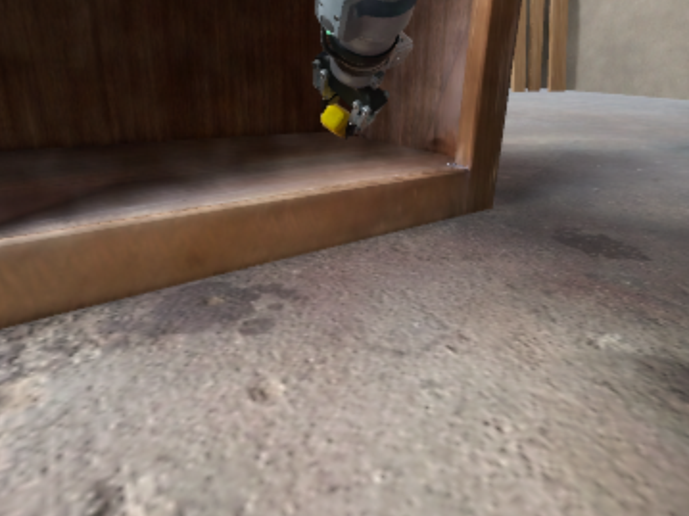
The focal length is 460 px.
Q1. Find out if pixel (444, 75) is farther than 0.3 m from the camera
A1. yes

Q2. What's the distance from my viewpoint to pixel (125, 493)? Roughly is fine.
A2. The z-distance from the camera to pixel (125, 493) is 0.23 m.

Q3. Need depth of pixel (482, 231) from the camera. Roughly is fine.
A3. The estimated depth of pixel (482, 231) from the camera is 0.56 m.

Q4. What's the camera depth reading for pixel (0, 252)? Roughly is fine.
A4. Relative to the camera, pixel (0, 252) sits at a depth of 0.33 m.

